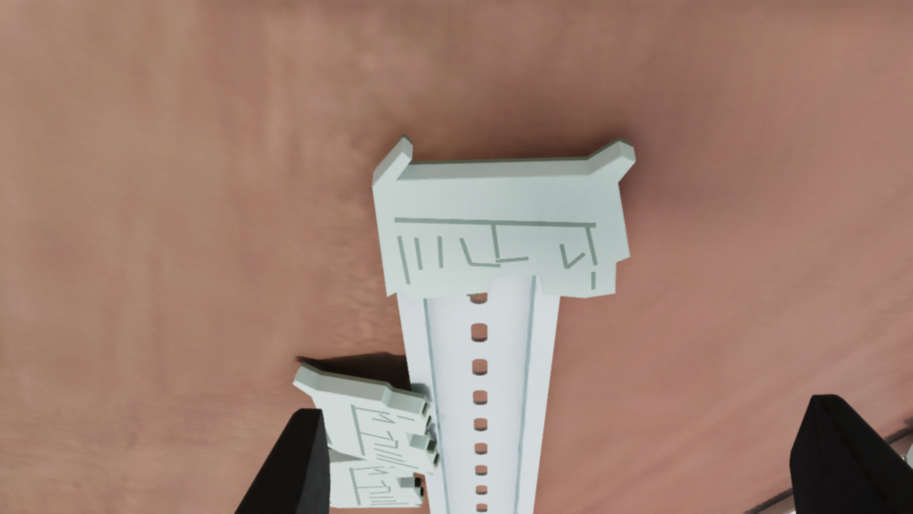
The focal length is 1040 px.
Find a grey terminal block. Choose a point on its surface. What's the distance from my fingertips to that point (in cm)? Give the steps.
Where the fingertips would meet: at (560, 429), depth ≈ 13.1 cm
Grey terminal block: at (416, 213), depth ≈ 19.1 cm
Ahead = object depth − fingertip depth = 19.1 − 13.1 = 6.0 cm
Right of the fingertips ≈ -2.0 cm
Down from the fingertips ≈ -3.0 cm
Total distance = √(ahead² + right² + down²) = √(6.0² + (-2.0)² + (-3.0)²) = 7.0 cm
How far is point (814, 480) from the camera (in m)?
0.125
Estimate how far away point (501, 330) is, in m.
0.251
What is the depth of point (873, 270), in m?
0.227
